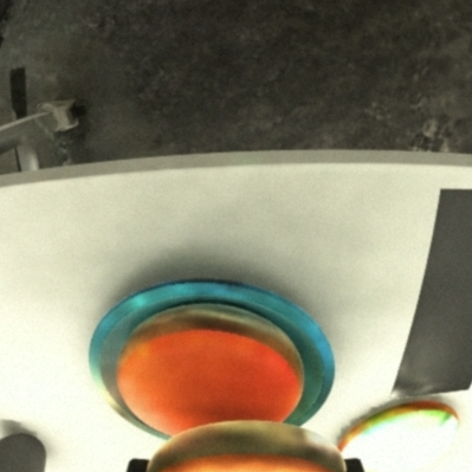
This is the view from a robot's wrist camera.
**To get the tool pointing straight at the dark grey toy at <10, 465>, which way do I go and by how much (mm)? Digits only. Positive means left and down.**
(+135, +61)

**left or right for the round flattened disc at <390, 456>**
right

**Is the round flattened disc at <390, 456> beyond where the jaws end up after a 28 mm advance along their pointing direction? (yes/no)**
Yes

